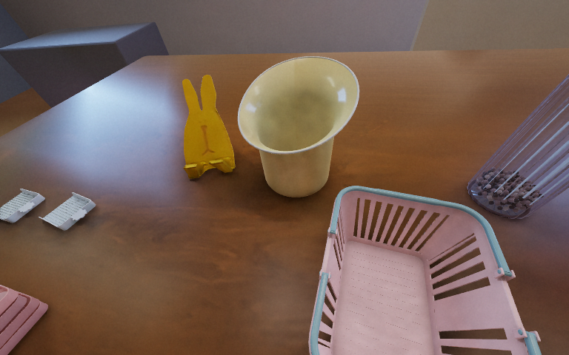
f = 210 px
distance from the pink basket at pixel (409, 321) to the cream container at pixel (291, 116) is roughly 29.2 centimeters
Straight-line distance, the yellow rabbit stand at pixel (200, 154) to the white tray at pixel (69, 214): 21.5 centimeters.
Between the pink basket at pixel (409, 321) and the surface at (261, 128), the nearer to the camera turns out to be the pink basket at pixel (409, 321).
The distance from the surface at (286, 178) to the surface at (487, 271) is 21.3 centimeters.
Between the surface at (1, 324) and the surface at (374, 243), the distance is 38.9 centimeters.
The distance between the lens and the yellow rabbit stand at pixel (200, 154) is 36.4 centimeters.
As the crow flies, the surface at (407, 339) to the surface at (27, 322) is 38.2 centimeters.
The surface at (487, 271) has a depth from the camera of 16.6 centimeters.
